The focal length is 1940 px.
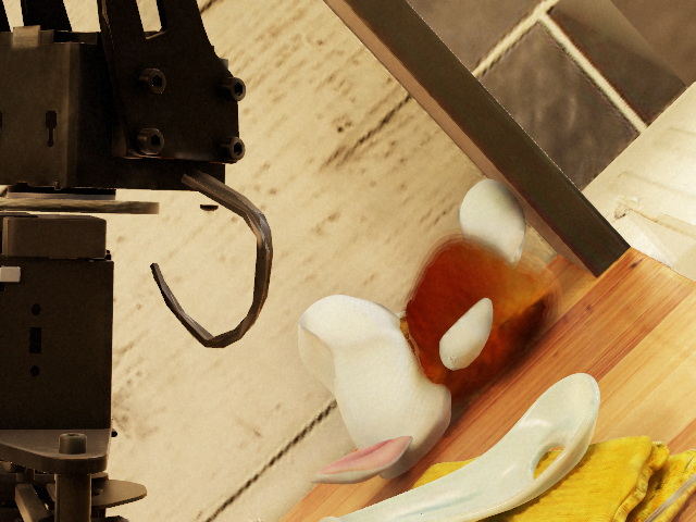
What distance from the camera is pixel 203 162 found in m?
0.409

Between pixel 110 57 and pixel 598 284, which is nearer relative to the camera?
pixel 110 57

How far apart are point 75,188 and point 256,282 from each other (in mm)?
41

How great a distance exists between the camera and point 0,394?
1.246 feet

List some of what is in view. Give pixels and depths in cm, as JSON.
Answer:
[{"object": "light blue brush", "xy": [471, 496], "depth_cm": 39.6}, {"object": "plush toy", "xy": [462, 309], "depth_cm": 49.6}]

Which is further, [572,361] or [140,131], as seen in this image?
[572,361]

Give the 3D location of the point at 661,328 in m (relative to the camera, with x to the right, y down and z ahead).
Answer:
(0.071, 0.015, 0.440)

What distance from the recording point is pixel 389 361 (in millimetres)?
501

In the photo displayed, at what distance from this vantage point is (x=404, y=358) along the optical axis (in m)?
0.502

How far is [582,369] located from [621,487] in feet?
0.340

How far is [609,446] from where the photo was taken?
37.6cm

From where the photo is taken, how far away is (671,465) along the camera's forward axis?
0.363m

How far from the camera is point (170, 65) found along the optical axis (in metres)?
0.391

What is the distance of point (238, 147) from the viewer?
40.6 cm

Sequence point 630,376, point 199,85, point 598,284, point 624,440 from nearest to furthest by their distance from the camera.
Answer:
1. point 624,440
2. point 199,85
3. point 630,376
4. point 598,284

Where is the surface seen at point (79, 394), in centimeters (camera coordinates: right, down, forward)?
(-5.3, 2.6, 38.3)

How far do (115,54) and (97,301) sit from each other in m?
0.049
